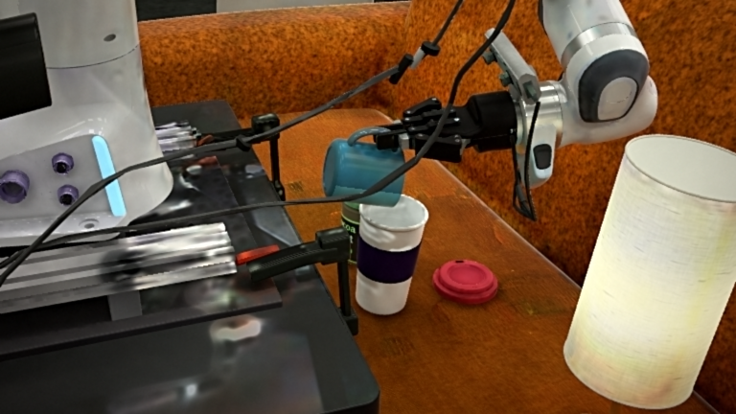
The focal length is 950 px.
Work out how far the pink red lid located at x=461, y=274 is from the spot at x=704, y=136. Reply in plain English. Roughly 38.8 cm.
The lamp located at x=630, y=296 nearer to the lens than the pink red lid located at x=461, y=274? yes
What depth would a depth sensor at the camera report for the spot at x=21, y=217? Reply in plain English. Around 80.7 cm.
